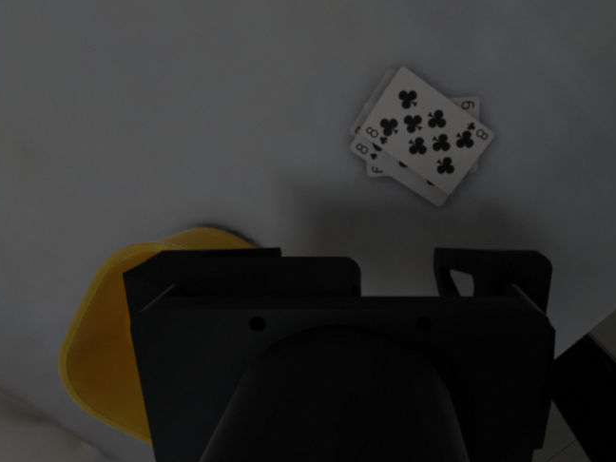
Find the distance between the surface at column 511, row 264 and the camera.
About 9.1 cm.
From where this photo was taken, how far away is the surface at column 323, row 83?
About 21.6 cm.
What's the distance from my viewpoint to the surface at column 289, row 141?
About 23.7 cm.
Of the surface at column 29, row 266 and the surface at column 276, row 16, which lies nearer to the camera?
The surface at column 276, row 16.
